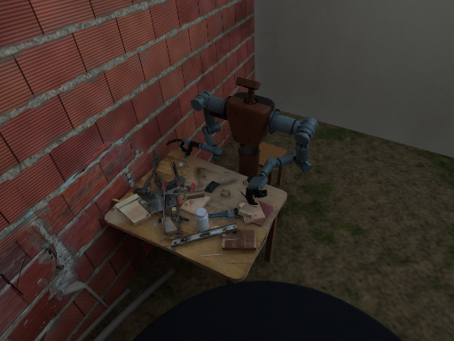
[request] Can you tell whether the pale wood board at pixel (140,216) is broader than 0.07 meters? Reply YES or NO.
[reply] YES
[request] What distance is the metal channel bar at pixel (197,236) from the camera at in m?
[reply] 1.76
[request] Measure the dark brown plank for me, longest side. Give it in m.
[reply] 0.18
[request] What's the depth of the red board at pixel (265,207) in this frame in m?
[reply] 1.94
